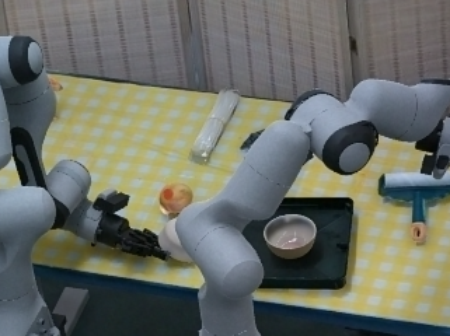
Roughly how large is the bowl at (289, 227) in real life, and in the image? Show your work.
Real span ≈ 11.6 cm
Edge pixels: (263, 236), (315, 236)
Apparent span = 315 - 263 = 52 px
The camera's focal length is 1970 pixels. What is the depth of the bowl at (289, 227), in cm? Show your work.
Distance from the camera = focal length · real span / apparent span = 1970 · 11.6 / 52 = 439.5 cm
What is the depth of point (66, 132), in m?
4.86
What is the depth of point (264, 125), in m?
4.80
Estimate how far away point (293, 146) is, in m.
3.83
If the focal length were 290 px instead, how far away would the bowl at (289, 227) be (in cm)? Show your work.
Distance from the camera = focal length · real span / apparent span = 290 · 11.6 / 52 = 64.7 cm
